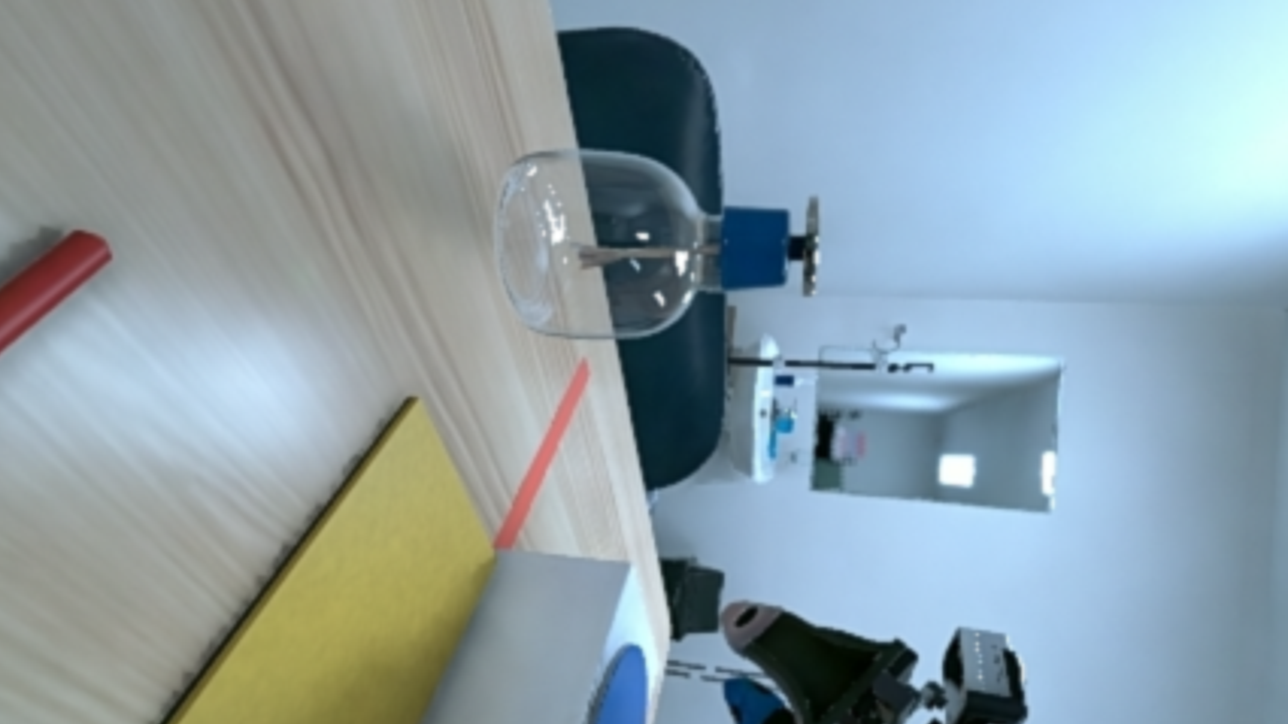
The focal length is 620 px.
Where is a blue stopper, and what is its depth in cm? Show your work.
Position in the image: (756, 246)
Endpoints: (721, 240), (817, 245)
Size in pixels = sqrt((817 - 721)^2 + (245 - 240)^2) = 96 px
Actual size: about 4.5 cm
Distance from the camera = focal length * actual size / size in pixels = 620 * 4.5 / 96 = 29.1 cm
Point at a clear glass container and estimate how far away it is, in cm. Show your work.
Position in the image: (565, 262)
Endpoints: (493, 243), (721, 243)
Size in pixels = 721 - 493 = 228 px
Actual size: about 10.9 cm
Distance from the camera = focal length * actual size / size in pixels = 620 * 10.9 / 228 = 29.6 cm
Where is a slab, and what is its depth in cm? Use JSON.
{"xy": [283, 674], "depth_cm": 19.6}
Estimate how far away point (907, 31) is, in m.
1.076
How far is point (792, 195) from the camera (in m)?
1.734
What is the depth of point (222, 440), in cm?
17.6
